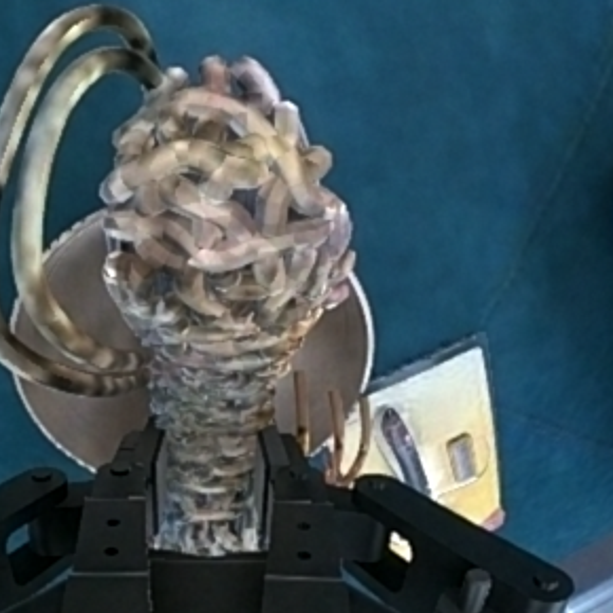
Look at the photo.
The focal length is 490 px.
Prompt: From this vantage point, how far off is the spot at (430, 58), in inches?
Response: 6.7

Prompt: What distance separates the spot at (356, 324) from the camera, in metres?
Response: 0.160

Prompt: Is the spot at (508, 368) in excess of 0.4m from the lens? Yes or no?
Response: No

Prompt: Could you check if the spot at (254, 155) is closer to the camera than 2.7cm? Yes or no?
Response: No

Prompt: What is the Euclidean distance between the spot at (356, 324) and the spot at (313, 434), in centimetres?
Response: 4.7

